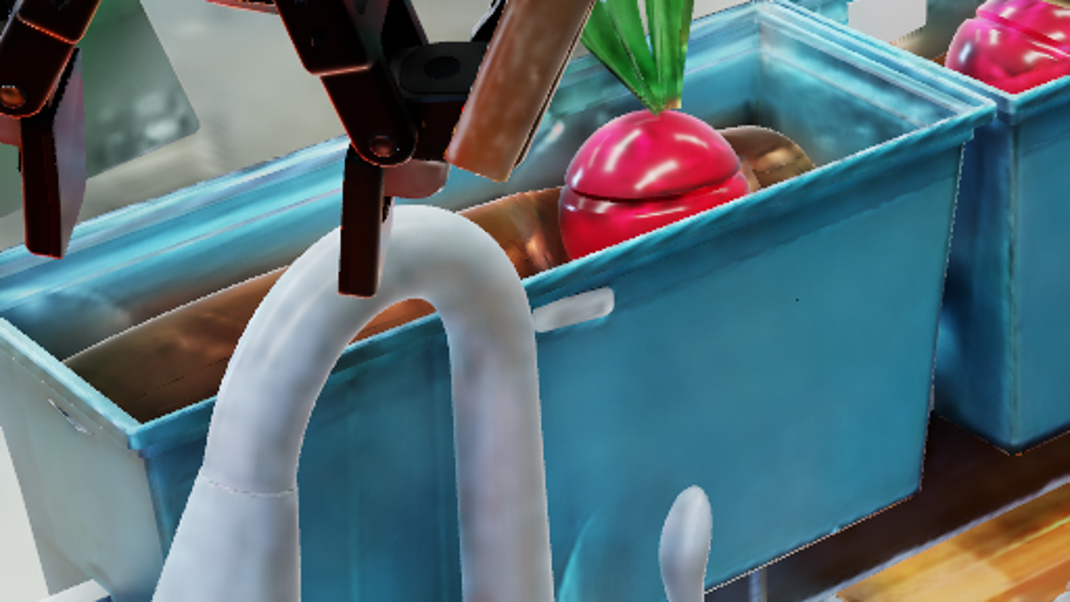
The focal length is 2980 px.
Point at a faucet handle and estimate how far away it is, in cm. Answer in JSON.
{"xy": [686, 548], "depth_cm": 73.0}
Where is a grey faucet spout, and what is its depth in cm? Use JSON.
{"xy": [262, 442], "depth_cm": 60.7}
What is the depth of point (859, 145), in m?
0.820
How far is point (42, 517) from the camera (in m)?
0.742
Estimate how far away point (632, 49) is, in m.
0.780
